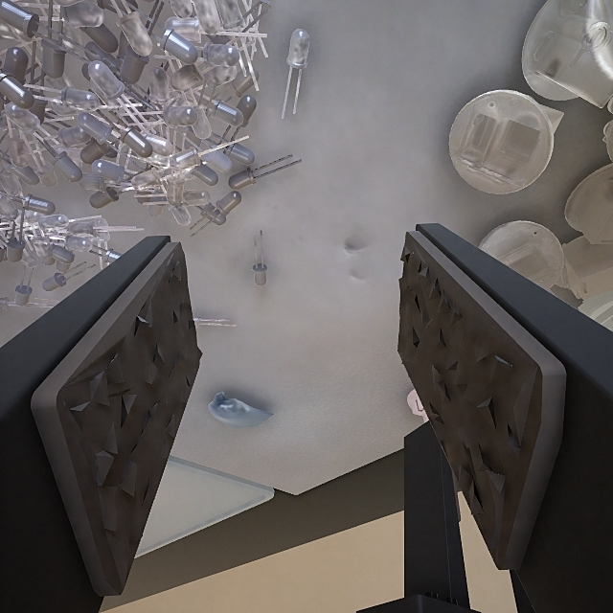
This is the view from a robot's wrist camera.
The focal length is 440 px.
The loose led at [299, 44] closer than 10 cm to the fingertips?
yep
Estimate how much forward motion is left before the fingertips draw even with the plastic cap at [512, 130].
7.1 cm
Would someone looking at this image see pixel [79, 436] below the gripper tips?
yep
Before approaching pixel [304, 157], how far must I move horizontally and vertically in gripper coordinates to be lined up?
right 0.4 cm, up 1.7 cm
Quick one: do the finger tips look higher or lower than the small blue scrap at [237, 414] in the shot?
higher
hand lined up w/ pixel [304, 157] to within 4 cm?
yep
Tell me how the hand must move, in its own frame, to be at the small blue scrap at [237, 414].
left 3.2 cm, down 12.2 cm, forward 12.5 cm
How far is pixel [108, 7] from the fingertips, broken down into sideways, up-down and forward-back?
left 4.4 cm, up 5.4 cm, forward 5.4 cm
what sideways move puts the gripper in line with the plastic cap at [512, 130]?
right 6.9 cm
